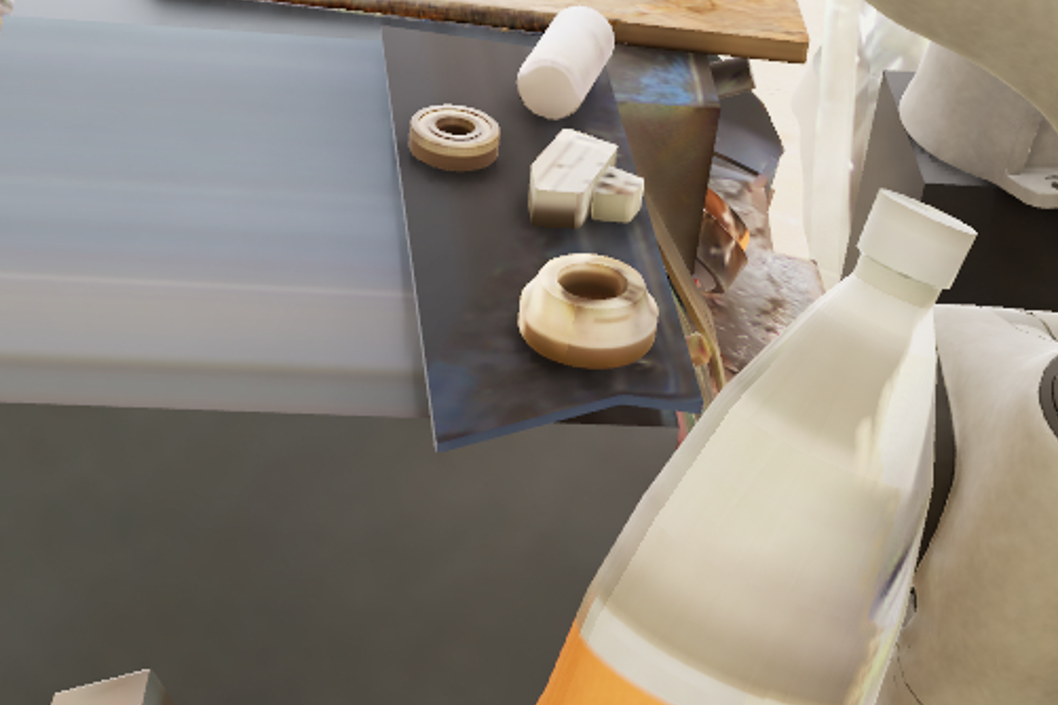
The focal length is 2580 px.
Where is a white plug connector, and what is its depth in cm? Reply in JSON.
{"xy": [567, 199], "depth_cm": 99.1}
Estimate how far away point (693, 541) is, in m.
0.800
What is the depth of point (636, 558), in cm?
81.4
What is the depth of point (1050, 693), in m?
0.927
